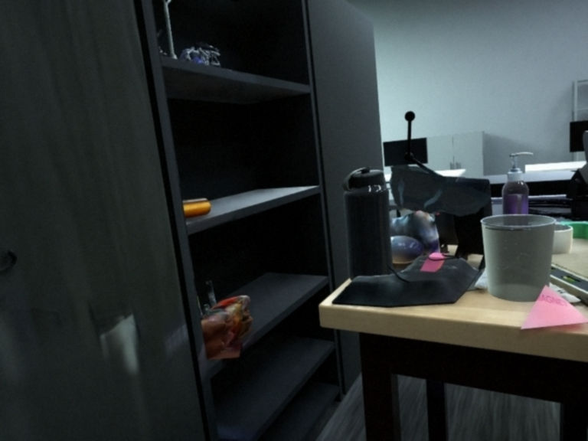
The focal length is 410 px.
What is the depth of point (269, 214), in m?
2.014
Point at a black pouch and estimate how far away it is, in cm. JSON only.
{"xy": [452, 283], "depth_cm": 67.2}
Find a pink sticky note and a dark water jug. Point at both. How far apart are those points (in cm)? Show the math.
Pink sticky note: pixel (556, 311), depth ≈ 55.4 cm
Dark water jug: pixel (375, 214), depth ≈ 73.4 cm
Offset across the image ≈ 24.9 cm
Depth offset = 73.4 − 55.4 = 18.0 cm
Distance = √(offset across the image² + depth offset²) = √(24.9² + 18.0²) = 30.7 cm
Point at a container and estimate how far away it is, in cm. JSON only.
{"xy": [514, 259], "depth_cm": 60.4}
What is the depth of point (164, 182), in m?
1.071
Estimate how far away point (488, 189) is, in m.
0.777
